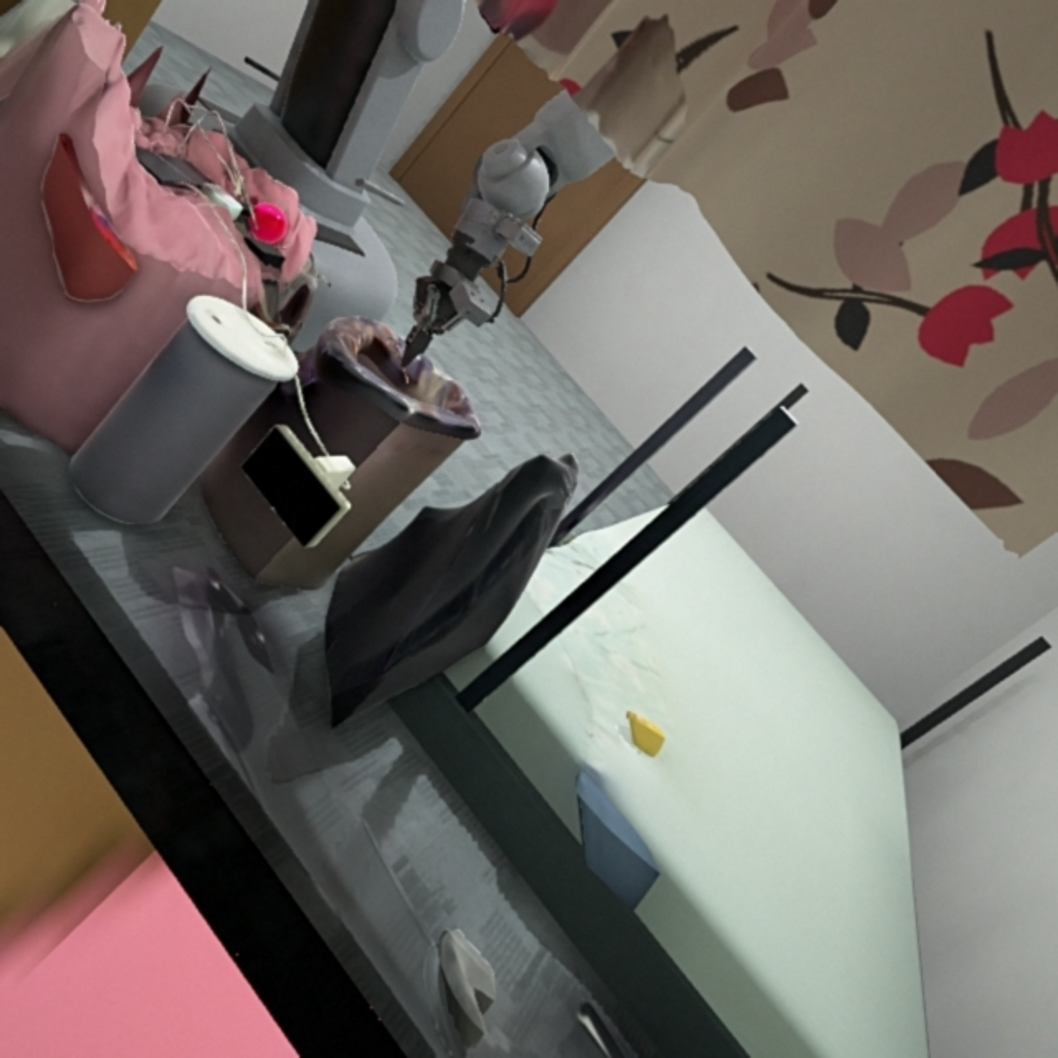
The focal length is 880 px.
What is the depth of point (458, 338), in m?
2.873
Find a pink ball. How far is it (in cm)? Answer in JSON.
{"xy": [270, 230], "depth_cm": 125.7}
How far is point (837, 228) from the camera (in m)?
0.773
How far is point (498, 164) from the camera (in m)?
1.158
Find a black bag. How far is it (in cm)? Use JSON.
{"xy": [384, 619], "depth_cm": 121.3}
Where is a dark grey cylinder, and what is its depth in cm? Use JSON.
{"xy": [129, 467], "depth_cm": 105.9}
